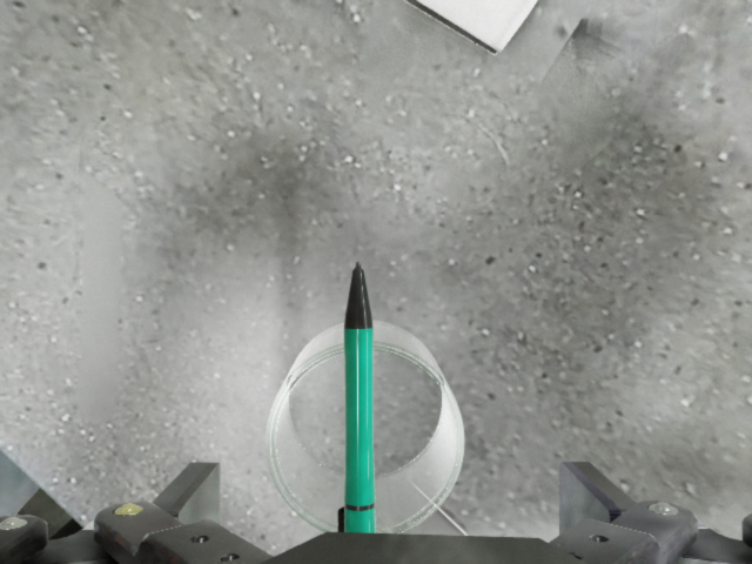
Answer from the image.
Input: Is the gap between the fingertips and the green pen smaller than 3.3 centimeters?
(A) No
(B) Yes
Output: A
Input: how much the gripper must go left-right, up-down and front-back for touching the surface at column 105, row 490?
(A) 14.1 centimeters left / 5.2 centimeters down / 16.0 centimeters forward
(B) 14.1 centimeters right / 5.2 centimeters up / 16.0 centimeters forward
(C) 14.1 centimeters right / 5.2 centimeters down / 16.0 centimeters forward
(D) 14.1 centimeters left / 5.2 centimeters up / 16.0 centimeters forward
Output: A
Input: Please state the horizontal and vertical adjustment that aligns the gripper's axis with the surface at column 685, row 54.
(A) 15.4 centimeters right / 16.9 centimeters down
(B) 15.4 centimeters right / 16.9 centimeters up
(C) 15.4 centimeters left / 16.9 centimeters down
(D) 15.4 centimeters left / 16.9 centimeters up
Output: B
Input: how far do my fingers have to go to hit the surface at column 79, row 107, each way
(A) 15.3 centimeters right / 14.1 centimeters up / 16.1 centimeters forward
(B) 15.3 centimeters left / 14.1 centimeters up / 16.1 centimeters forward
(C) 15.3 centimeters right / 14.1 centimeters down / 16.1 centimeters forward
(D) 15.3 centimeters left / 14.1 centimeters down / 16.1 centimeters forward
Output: B
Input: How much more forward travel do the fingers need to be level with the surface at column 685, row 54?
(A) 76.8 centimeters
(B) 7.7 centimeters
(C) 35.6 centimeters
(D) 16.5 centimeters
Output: D
